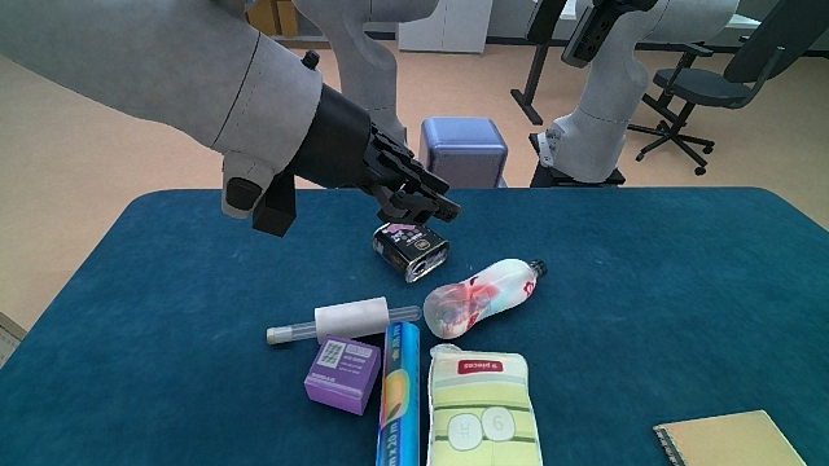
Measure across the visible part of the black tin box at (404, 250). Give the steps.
Actual span ≈ 9.0 cm
Opposite edges: (391, 264), (428, 227)
Span in pixels = √((428 − 391)² + (264 − 227)²) = 52 px
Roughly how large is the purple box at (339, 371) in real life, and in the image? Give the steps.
Actual span ≈ 7.7 cm
Opposite edges: (313, 362), (374, 383)
Span in pixels = √((374 − 313)² + (383 − 362)²) = 65 px
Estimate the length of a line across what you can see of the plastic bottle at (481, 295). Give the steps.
Actual span ≈ 5.9 cm
Opposite edges: (472, 276), (491, 314)
Span in pixels = √((491 − 472)² + (314 − 276)²) = 42 px
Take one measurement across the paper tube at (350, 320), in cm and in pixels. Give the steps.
Actual span ≈ 9.4 cm
Opposite edges: (316, 326), (388, 314)
Span in pixels = √((388 − 316)² + (326 − 314)²) = 73 px
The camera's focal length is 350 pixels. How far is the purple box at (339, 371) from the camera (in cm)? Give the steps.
Depth = focal length × actual span ÷ span in pixels = 350 × 7.7 ÷ 65 = 41.5 cm
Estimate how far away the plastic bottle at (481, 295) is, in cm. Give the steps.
Depth = focal length × actual span ÷ span in pixels = 350 × 5.9 ÷ 42 = 49.2 cm
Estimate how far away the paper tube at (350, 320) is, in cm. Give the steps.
Depth = focal length × actual span ÷ span in pixels = 350 × 9.4 ÷ 73 = 45.1 cm
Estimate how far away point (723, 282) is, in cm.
61.4
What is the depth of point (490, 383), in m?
0.388
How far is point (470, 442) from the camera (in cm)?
34.6
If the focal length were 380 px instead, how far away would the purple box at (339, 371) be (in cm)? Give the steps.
Depth = focal length × actual span ÷ span in pixels = 380 × 7.7 ÷ 65 = 45.0 cm
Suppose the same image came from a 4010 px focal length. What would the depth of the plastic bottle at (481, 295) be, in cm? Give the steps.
Depth = focal length × actual span ÷ span in pixels = 4010 × 5.9 ÷ 42 = 563.3 cm
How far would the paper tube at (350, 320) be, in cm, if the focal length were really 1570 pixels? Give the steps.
Depth = focal length × actual span ÷ span in pixels = 1570 × 9.4 ÷ 73 = 202.2 cm
